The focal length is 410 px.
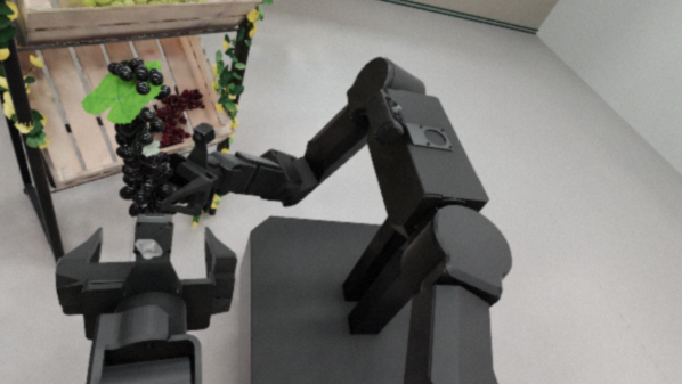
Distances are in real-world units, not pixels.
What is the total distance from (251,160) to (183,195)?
0.685 feet

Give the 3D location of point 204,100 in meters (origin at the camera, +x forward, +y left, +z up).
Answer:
(1.190, 0.403, 0.270)

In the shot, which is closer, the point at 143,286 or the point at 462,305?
the point at 143,286

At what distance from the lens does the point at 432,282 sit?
1.760 feet

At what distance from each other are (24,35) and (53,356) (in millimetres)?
825

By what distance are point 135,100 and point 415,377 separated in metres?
0.471

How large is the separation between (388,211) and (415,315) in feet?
0.689

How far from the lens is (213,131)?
66.9 centimetres

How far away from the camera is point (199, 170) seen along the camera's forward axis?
26.80 inches

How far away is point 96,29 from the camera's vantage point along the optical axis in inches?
28.88

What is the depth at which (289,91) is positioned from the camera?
2180 millimetres

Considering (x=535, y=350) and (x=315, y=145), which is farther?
(x=535, y=350)

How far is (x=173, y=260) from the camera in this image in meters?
1.354

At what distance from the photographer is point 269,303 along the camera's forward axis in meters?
1.093

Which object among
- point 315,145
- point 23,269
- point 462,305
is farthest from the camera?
point 23,269

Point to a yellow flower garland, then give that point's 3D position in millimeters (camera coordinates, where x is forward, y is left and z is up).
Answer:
[8, 32], at (651, 551, 264)

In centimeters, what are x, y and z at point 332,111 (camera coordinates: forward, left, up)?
(219.2, 4.8, 43.7)

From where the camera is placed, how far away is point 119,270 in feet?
1.121
